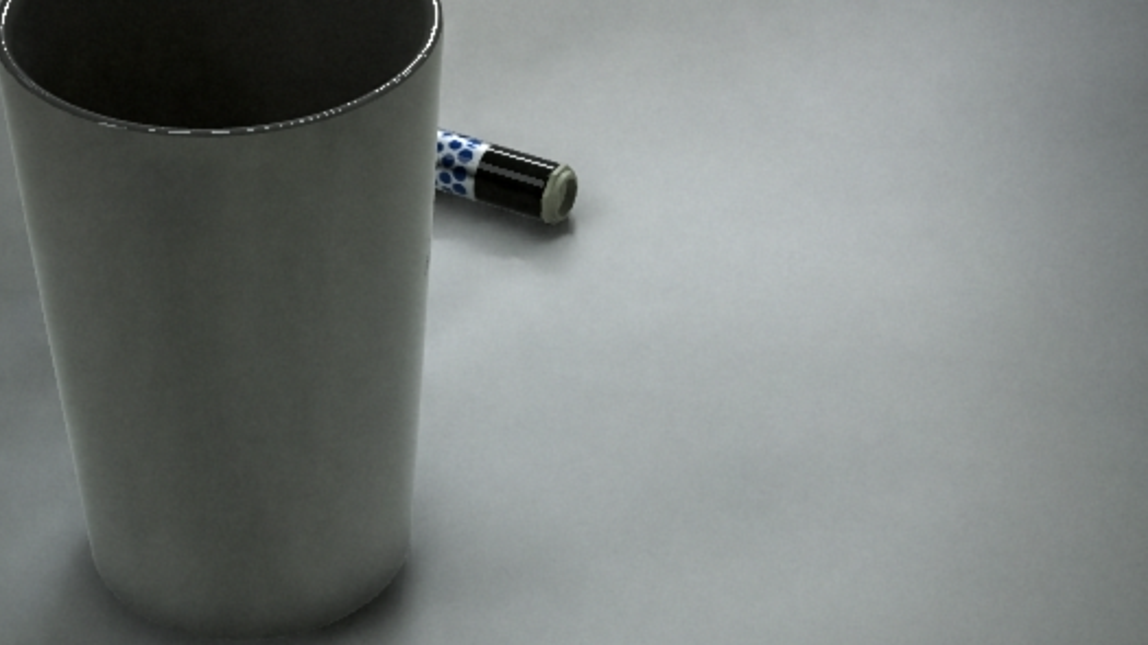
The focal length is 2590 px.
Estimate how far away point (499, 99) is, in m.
0.71
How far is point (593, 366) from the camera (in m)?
0.61
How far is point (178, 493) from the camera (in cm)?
51.1
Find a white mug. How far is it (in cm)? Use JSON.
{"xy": [206, 366], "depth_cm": 48.7}
